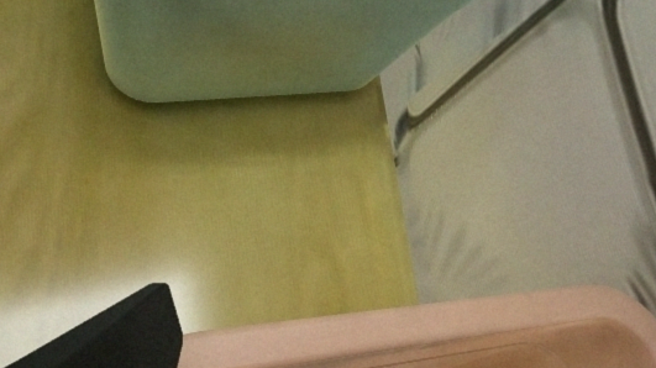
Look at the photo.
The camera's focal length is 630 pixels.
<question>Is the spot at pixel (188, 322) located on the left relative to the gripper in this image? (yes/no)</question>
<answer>yes</answer>
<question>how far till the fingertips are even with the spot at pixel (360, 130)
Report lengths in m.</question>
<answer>about 0.303 m</answer>
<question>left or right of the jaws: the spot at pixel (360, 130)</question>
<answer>left</answer>
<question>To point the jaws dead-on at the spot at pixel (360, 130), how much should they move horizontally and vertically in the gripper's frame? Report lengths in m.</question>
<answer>0.040 m left / 0.118 m down</answer>
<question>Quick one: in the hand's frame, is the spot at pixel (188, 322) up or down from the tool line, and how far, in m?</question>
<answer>0.169 m down</answer>
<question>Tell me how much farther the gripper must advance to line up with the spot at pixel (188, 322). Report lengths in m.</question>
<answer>about 0.169 m</answer>
